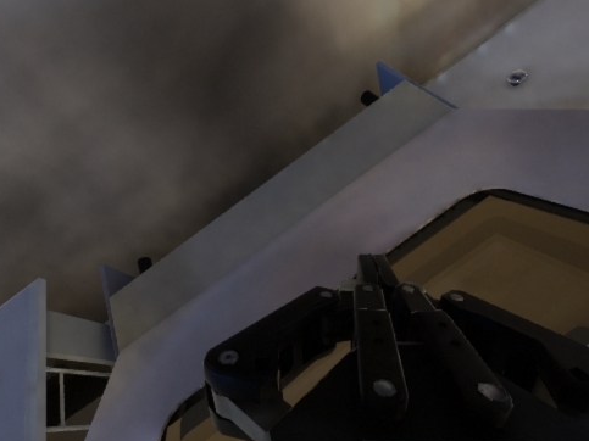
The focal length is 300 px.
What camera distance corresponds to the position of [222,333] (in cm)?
39.0

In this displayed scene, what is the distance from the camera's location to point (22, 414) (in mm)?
400

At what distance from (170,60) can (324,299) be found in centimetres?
55.8

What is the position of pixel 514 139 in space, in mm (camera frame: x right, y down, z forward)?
(267, -93, 356)

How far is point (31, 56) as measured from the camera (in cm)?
47.6

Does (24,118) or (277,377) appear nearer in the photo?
(277,377)

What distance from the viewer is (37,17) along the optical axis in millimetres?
457

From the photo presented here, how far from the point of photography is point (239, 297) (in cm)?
43.7

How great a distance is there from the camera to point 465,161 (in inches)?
14.93

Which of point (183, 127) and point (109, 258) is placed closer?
point (183, 127)

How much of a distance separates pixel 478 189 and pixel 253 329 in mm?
321

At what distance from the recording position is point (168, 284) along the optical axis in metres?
0.568

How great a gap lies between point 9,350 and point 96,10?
20.25 inches

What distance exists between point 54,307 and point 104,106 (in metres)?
0.510

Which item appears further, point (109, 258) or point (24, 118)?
point (109, 258)

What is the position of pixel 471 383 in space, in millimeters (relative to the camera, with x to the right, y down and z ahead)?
(45, 42, 69)

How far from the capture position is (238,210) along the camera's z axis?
0.596m

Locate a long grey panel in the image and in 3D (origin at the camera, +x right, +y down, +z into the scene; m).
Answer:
[129,313], at (-0.299, 0.180, 0.568)
